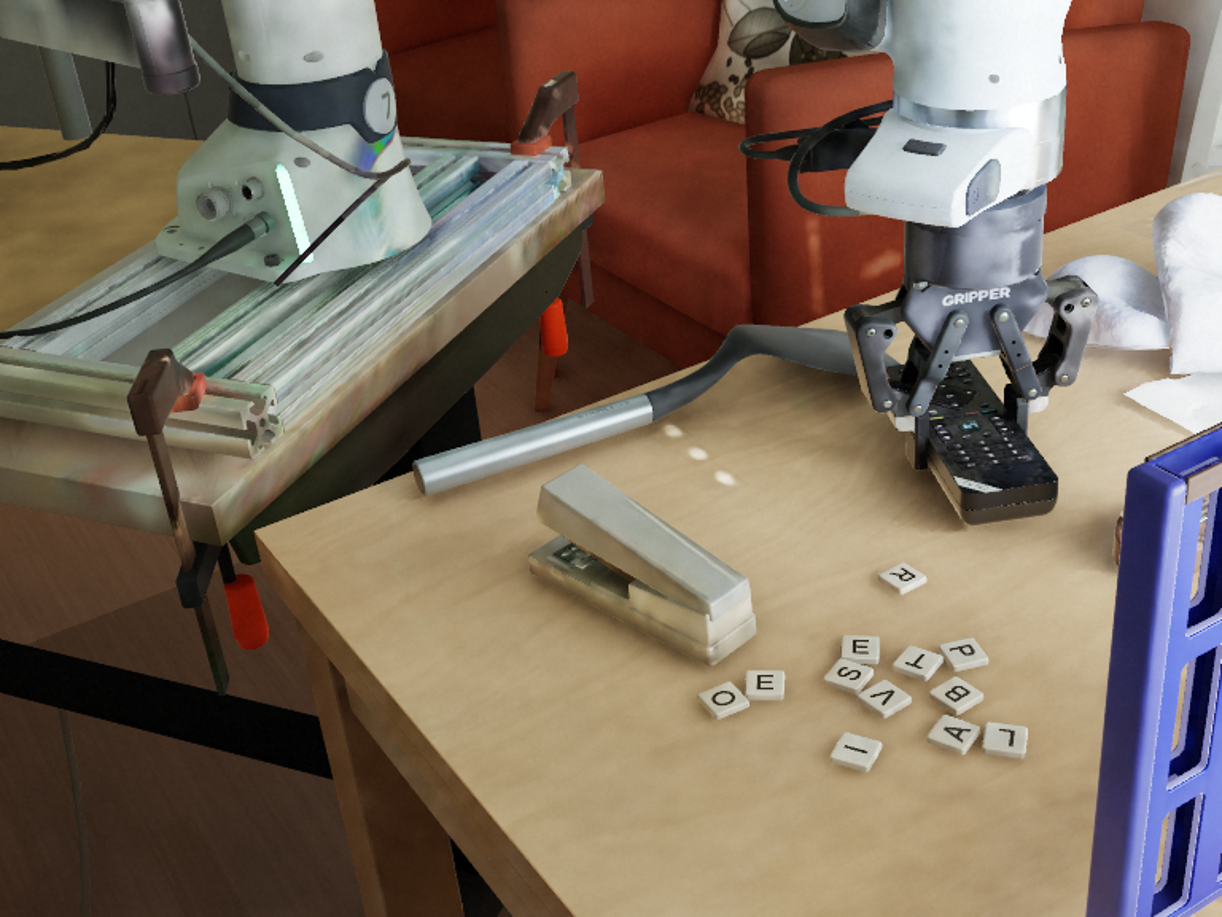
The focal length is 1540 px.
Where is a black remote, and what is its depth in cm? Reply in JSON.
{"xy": [980, 430], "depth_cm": 89.2}
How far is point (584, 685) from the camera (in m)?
0.77
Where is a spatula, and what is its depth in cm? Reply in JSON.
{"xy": [839, 354], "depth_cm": 102.1}
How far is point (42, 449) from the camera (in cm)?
107.1
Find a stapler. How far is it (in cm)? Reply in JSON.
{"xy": [605, 567], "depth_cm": 83.5}
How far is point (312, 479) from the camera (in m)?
1.10
